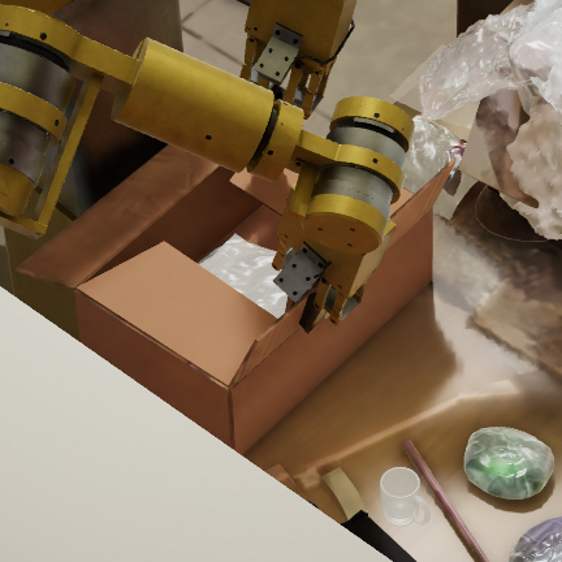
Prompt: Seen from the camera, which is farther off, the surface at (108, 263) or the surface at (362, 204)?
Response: the surface at (108, 263)

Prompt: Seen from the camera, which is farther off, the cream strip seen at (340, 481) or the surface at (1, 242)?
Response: the surface at (1, 242)

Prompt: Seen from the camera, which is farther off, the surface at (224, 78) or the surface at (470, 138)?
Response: the surface at (470, 138)

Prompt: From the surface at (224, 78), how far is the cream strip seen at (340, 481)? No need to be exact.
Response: about 56 centimetres

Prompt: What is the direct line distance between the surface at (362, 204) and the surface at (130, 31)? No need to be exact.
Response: about 59 centimetres

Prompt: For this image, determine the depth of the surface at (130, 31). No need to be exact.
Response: about 266 centimetres

